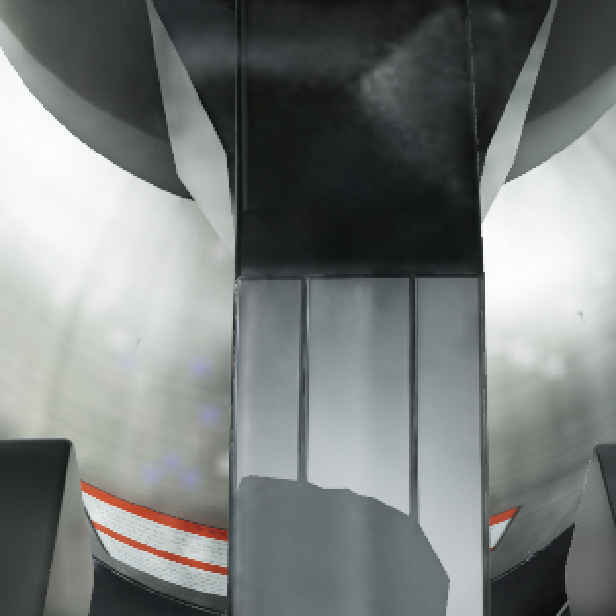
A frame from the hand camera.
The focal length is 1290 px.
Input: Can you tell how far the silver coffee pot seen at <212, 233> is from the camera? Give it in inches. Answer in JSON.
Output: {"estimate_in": 6.5}
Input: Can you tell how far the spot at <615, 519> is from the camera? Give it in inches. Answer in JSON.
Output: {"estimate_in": 4.4}
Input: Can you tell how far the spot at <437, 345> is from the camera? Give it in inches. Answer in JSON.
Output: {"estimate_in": 4.7}
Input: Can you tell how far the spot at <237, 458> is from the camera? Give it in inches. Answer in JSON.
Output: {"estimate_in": 4.6}
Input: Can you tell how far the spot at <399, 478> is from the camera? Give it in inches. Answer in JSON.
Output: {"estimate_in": 4.6}
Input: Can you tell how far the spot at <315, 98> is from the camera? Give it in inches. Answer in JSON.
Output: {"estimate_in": 4.9}
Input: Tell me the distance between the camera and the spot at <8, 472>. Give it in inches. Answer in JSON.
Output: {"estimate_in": 4.5}
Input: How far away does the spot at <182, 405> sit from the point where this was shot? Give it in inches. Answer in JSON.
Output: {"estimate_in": 6.8}
